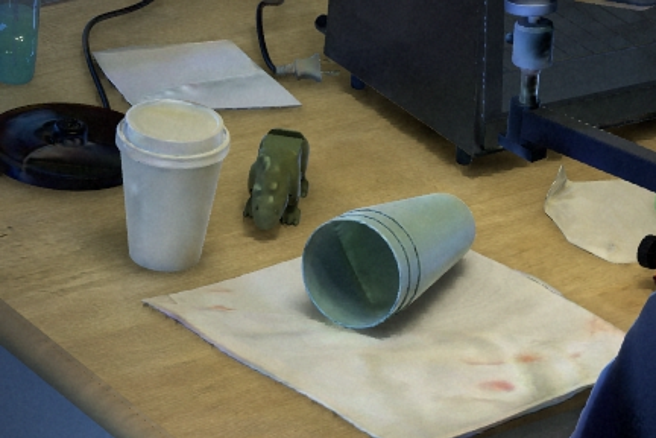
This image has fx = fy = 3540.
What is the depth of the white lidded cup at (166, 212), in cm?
281.5
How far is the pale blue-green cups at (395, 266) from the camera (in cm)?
273.8
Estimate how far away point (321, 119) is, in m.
3.105
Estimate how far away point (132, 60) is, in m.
3.151
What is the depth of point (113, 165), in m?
2.949
